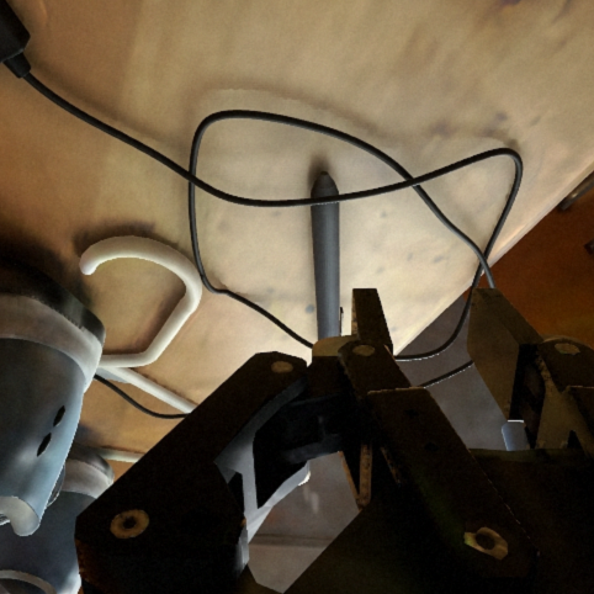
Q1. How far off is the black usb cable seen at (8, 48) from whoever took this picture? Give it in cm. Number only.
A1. 16.3

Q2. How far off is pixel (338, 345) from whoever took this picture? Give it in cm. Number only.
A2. 13.7

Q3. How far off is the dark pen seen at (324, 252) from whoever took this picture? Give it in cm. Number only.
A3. 24.3

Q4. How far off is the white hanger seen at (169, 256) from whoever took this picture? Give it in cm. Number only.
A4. 24.4

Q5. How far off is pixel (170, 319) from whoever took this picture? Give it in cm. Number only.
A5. 28.4

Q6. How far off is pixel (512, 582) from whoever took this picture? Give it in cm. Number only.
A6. 6.5

